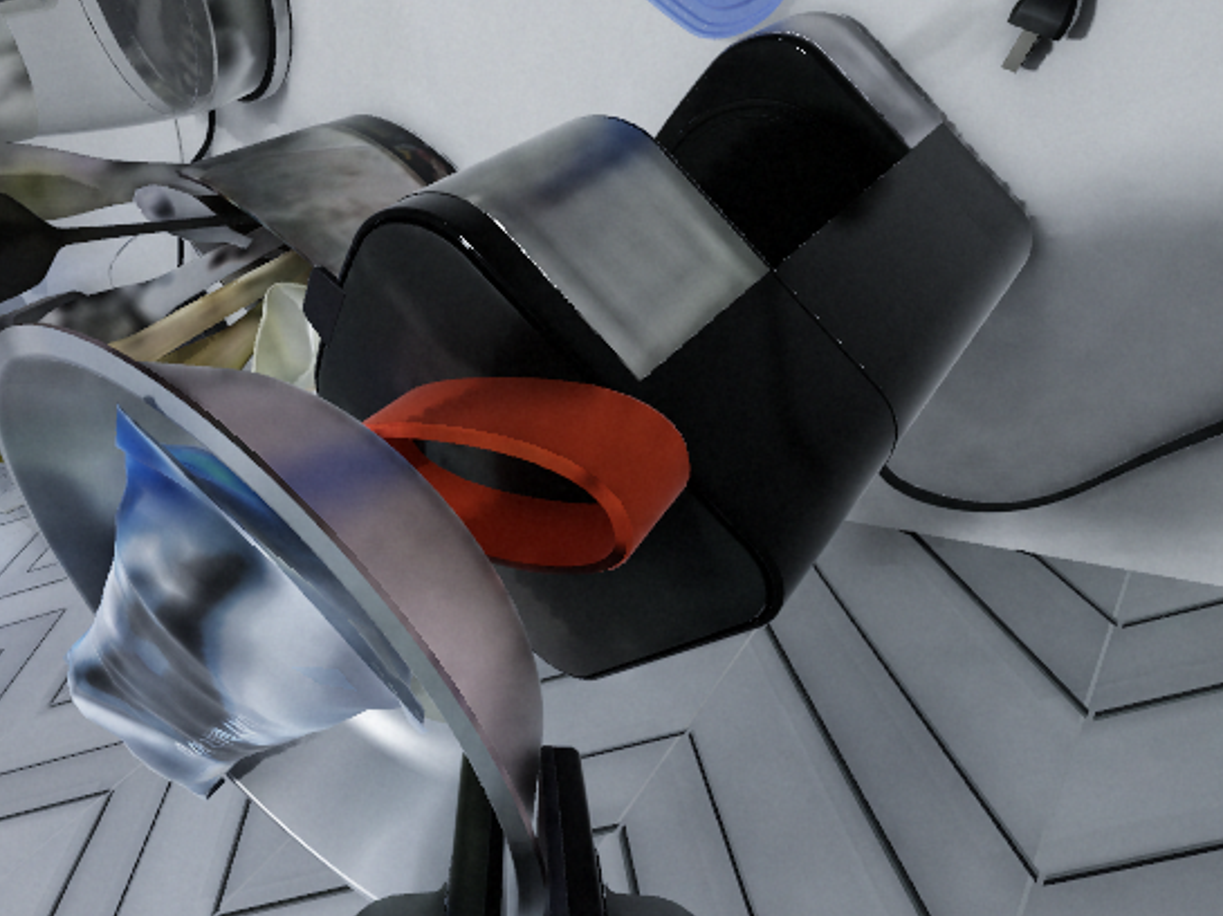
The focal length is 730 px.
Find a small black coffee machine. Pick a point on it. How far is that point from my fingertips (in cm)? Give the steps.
Where the fingertips would meet: at (520, 794), depth ≈ 11.8 cm
Small black coffee machine: at (880, 232), depth ≈ 26.1 cm
Forward = object depth - fingertip depth = 26.1 - 11.8 = 14.3 cm
Right of the fingertips ≈ 13.1 cm
Down from the fingertips ≈ -14.7 cm
Distance = √(forward² + right² + down²) = √(14.3² + 13.1² + (-14.7)²) = 24.3 cm
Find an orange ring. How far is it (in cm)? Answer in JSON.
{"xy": [575, 429], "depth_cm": 17.1}
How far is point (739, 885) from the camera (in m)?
0.301
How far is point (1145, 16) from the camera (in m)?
0.261
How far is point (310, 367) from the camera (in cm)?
47.8
